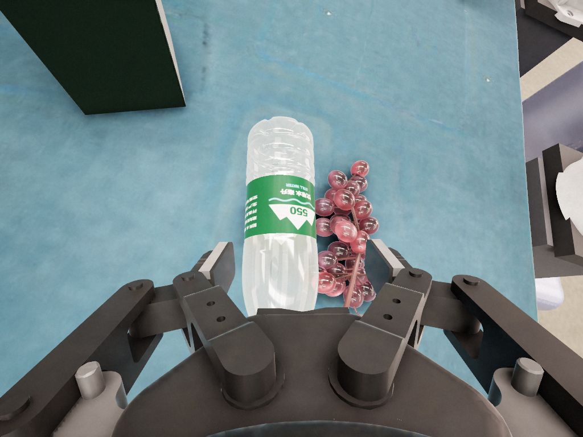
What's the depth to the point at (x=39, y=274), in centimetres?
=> 21.0 centimetres.
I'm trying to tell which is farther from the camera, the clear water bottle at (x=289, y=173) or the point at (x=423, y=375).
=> The clear water bottle at (x=289, y=173).
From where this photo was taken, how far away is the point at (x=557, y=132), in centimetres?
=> 51.4 centimetres.
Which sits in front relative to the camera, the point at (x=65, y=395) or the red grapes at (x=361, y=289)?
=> The point at (x=65, y=395).
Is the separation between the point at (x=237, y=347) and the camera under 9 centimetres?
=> Yes.
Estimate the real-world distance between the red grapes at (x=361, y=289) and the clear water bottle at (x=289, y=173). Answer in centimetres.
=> 13.1 centimetres.
